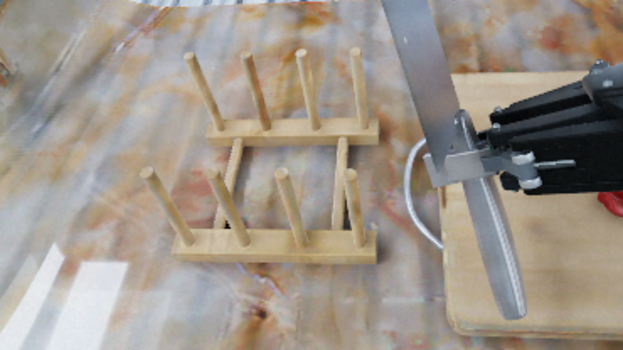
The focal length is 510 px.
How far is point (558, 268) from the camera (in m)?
0.354
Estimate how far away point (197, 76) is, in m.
0.414
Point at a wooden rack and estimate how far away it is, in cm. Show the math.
Pixel: (255, 243)
Opposite edges: (259, 77), (259, 262)
Size in the image = 262 - 77 = 185 px
Real size ≈ 14.7 cm
Distance from the camera = focal length × real size / size in the image = 510 × 14.7 / 185 = 40.5 cm
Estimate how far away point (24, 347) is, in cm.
36.6
